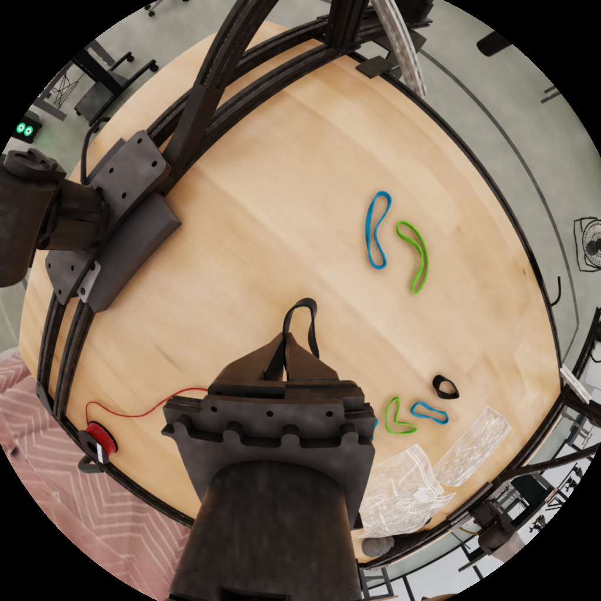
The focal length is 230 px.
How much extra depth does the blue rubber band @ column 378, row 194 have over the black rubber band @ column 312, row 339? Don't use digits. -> thirty-seven millimetres
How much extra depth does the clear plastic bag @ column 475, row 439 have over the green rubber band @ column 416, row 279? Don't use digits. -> thirty-two millimetres
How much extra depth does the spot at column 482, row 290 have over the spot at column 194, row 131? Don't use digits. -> seventy-four millimetres
